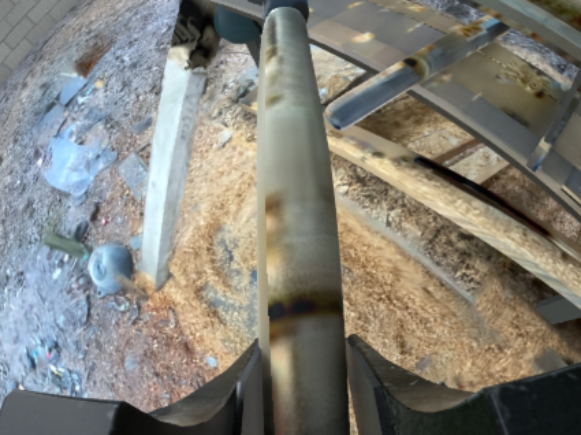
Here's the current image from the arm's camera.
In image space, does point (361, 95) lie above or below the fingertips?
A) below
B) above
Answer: B)
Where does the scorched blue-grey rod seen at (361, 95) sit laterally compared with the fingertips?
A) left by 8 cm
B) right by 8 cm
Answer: B)
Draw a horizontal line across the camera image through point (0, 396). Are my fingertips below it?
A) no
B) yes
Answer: A)
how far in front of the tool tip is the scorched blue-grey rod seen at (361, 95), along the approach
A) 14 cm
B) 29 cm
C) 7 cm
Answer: B)
